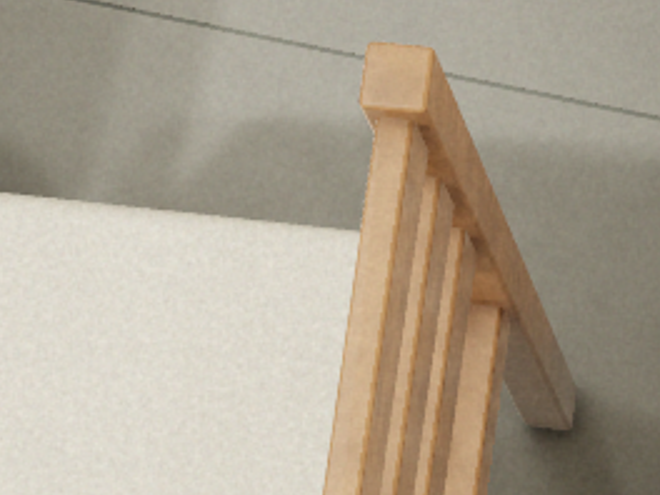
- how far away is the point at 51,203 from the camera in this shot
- 2.36 m
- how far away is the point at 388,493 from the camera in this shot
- 1.98 m
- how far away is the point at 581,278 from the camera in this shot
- 2.78 m
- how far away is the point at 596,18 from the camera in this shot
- 2.82 m
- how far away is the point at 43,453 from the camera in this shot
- 2.32 m
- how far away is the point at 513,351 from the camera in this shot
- 2.48 m
